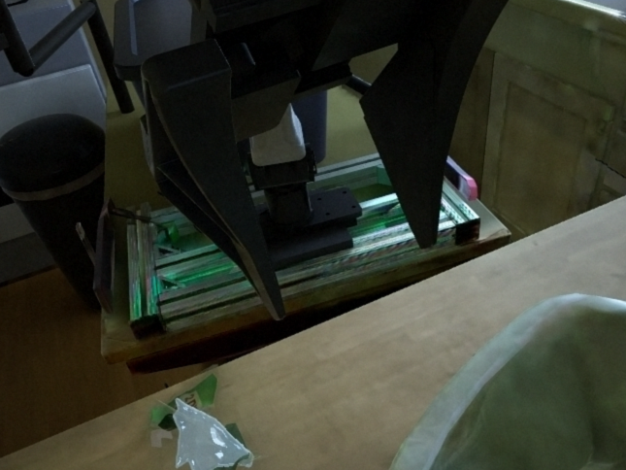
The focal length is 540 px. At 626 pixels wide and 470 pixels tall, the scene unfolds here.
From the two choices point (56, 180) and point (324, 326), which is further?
point (56, 180)

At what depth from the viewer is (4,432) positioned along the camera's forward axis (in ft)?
5.05

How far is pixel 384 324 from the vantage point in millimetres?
538

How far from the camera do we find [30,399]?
5.314 feet

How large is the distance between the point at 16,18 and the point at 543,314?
1802mm

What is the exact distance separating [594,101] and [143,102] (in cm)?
99.3

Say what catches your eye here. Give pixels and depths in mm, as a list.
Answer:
- crumpled plastic wrapper [212, 420]: 415 mm

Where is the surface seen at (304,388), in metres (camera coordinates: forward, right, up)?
(0.491, -0.008, -0.140)

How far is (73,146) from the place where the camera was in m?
1.51

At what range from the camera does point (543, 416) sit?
0.25m

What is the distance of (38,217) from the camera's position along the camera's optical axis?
1581mm

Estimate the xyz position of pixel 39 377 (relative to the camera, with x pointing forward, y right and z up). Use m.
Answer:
(1.682, -0.861, -0.447)

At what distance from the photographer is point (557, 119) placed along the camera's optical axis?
1364mm

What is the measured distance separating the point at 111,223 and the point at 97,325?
1.08 m

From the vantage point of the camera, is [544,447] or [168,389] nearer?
[544,447]

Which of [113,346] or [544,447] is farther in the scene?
[113,346]

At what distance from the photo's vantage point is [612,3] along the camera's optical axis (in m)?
1.17

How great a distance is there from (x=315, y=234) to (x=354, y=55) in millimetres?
564
